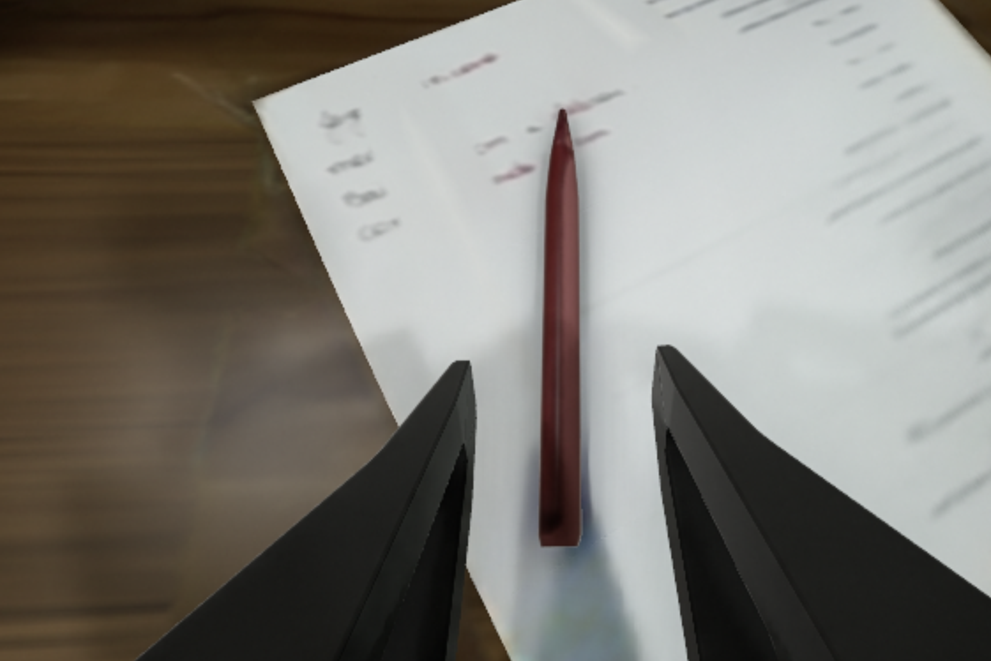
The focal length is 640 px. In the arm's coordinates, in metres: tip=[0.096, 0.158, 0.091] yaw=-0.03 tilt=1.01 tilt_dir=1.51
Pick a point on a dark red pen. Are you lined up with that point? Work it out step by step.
Dark red pen: pixel (557, 446)
Going straight down, the gripper lands at: (557, 408)
Error right in the picture ≈ -0.001 m
Error up in the picture ≈ -0.009 m
Picture right, in the arm's axes = (cos(yaw), sin(yaw)) = (cos(-0.03), sin(-0.03)) = (1.000, -0.030)
Picture up, in the arm's axes = (-sin(yaw), cos(yaw)) = (0.030, 1.000)
Move = error right × picture right + error up × picture up = -0.001 × (1.000, -0.030) + (-0.009) × (0.030, 1.000) = (-0.001, -0.009) m
Goal = tip + move = (0.096, 0.158) + (-0.001, -0.009) = (0.095, 0.149) m
Distance to move = √((-0.001)² + (-0.009)²) = 0.009 m
Lined up (within 0.02 m)? 0.009 < 0.02, so yes
